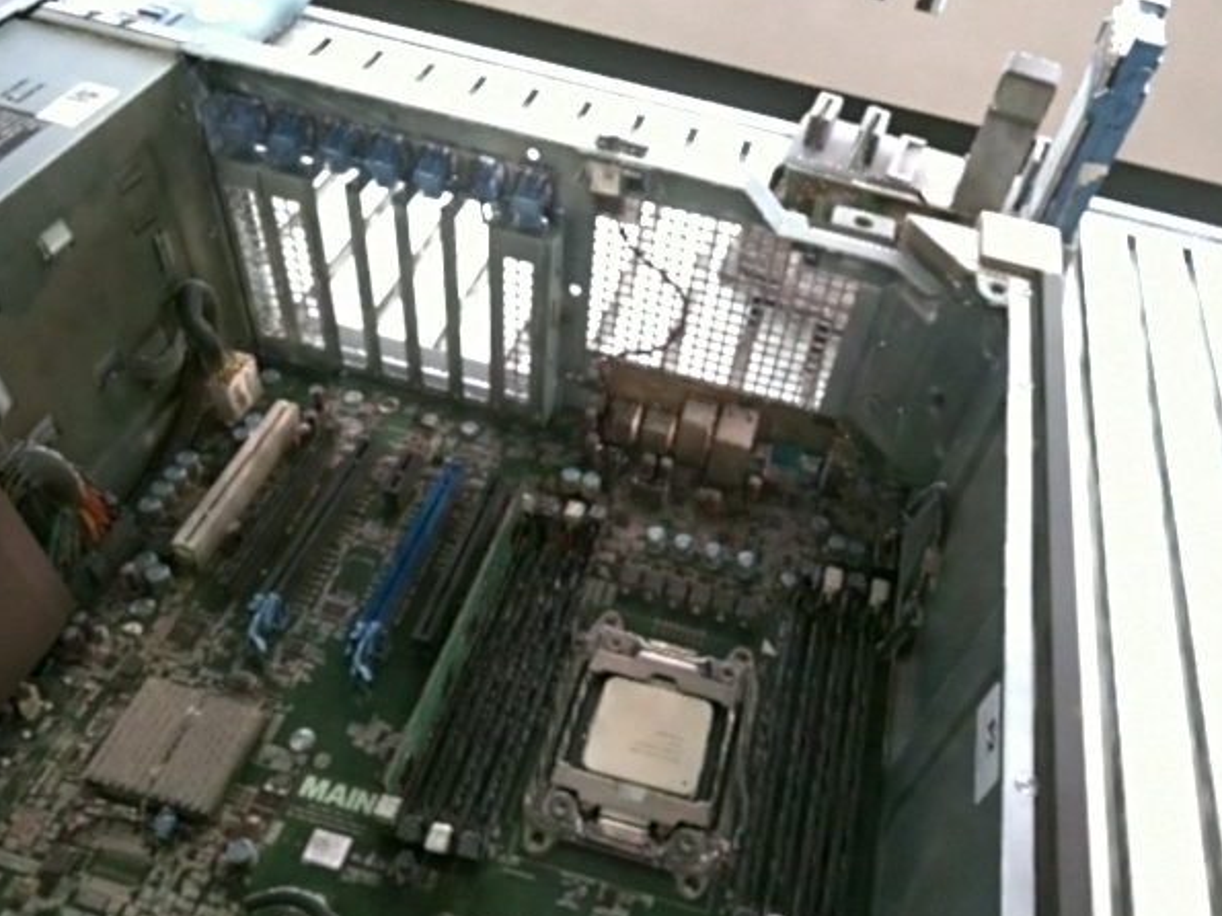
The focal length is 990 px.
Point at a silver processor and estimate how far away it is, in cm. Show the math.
Location: (652, 742)
Edge pixels: (633, 796), (662, 680)
Size in the image = √((662 - 633)² + (796 - 680)²) = 120 px
Physical size ≈ 4.8 cm
Distance from the camera = focal length × physical size / size in the image = 990 × 4.8 / 120 = 39.6 cm
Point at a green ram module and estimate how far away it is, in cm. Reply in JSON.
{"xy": [498, 561], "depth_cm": 39.7}
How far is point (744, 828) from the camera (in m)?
0.354
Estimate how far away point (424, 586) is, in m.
0.410
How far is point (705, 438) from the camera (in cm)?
45.8
